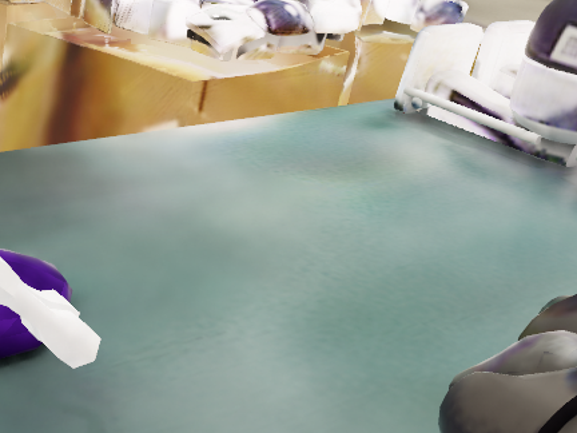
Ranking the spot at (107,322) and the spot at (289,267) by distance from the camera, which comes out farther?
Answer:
spot at (289,267)
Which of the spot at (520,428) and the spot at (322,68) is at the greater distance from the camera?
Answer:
spot at (322,68)
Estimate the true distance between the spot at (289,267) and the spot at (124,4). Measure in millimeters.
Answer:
1263
